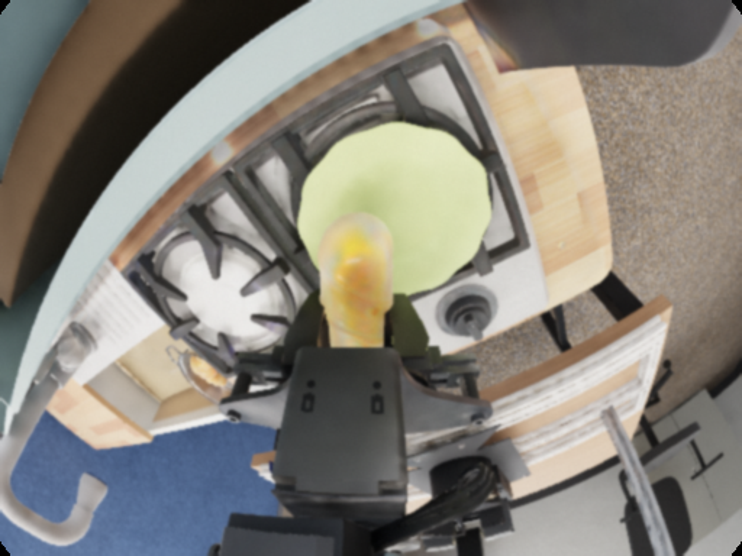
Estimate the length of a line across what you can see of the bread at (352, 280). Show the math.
Physical size ≈ 2.9 cm
Edges: (320, 280), (392, 280)
Size in the image = 392 - 320 = 72 px
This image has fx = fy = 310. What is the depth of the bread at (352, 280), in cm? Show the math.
Depth = focal length × physical size / size in the image = 310 × 2.9 / 72 = 12.5 cm
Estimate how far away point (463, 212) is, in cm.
15.8
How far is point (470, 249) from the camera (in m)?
0.168
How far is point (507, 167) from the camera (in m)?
0.168
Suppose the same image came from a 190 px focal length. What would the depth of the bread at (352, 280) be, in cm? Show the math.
Depth = focal length × physical size / size in the image = 190 × 2.9 / 72 = 7.7 cm
